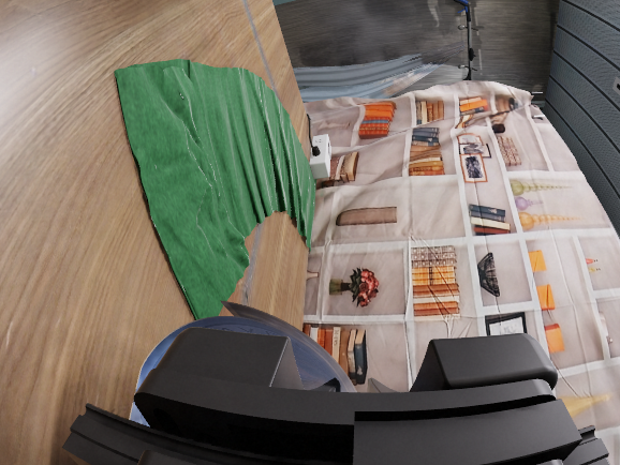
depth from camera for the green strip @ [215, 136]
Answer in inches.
About 15.7 inches.
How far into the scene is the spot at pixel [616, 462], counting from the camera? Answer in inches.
About 11.7 inches.
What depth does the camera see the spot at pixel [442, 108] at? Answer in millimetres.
About 993 millimetres.
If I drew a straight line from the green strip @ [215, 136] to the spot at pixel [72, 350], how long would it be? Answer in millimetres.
About 312 millimetres.
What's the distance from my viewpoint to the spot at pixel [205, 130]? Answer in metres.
About 0.373 metres.
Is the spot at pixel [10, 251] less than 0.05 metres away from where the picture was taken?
No.
